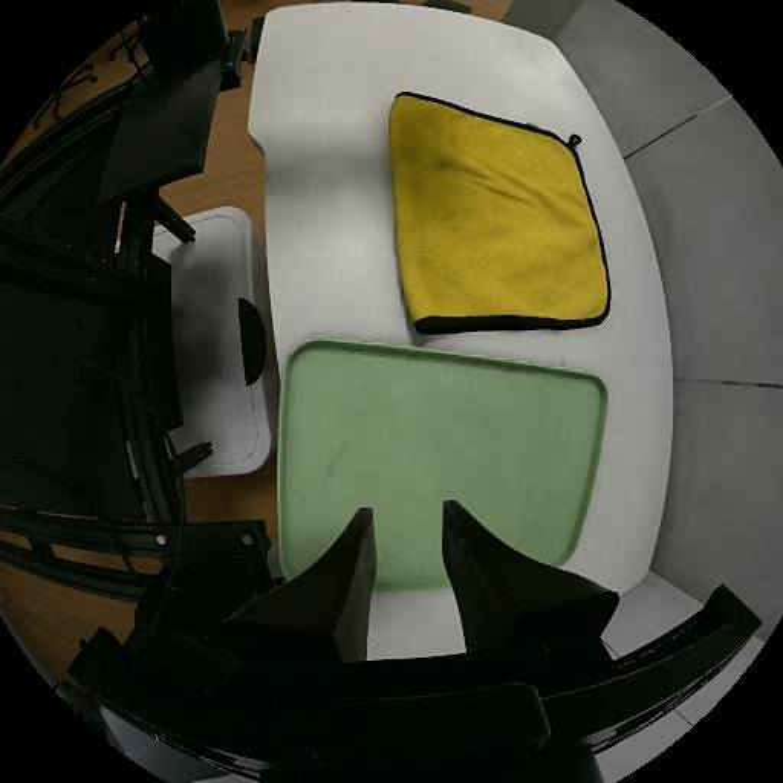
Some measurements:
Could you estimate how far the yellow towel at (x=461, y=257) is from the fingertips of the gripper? 10.0 in.
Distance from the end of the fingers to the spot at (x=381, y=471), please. The gap is 7.3 in.
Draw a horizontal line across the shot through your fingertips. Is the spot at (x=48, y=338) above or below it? In the shot, the spot at (x=48, y=338) is above the fingertips.
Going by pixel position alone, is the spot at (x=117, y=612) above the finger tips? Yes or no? No.
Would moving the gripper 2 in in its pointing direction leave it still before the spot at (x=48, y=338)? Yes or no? Yes.
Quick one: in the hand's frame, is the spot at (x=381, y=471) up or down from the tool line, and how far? The up/down move of the end effector in its own frame that lines it up with the spot at (x=381, y=471) is 2.4 in down.
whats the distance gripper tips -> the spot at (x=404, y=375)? 7.5 in, roughly.
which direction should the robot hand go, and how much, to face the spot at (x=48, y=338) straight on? The move is 16.4 in left and 3.7 in up.
